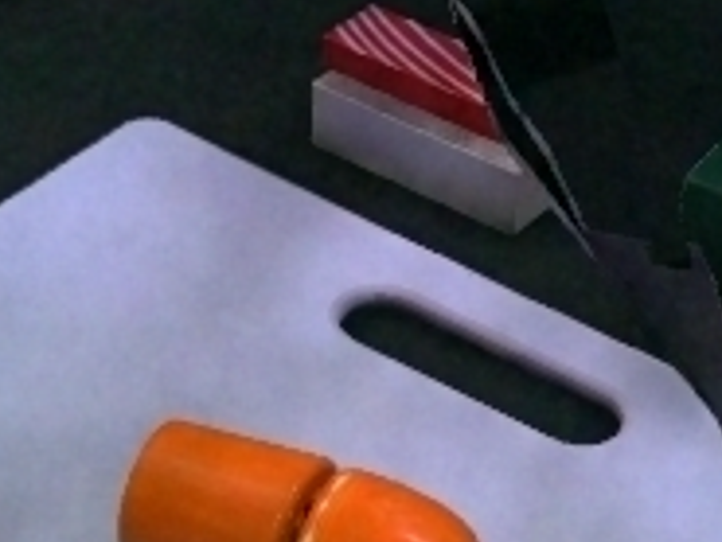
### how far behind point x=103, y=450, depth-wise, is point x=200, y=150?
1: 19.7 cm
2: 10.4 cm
2

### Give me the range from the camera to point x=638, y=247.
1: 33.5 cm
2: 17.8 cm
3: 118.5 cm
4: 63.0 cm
1

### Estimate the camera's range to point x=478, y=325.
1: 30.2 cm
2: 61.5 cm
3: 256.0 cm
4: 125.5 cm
2

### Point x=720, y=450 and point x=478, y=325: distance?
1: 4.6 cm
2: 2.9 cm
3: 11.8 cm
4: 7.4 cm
4

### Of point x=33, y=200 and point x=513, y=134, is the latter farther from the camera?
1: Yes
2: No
2

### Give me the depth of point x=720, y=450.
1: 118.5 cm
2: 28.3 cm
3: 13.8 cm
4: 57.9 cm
4

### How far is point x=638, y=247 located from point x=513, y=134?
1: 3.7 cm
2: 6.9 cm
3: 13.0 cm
1

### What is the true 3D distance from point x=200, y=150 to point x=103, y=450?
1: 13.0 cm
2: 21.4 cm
1

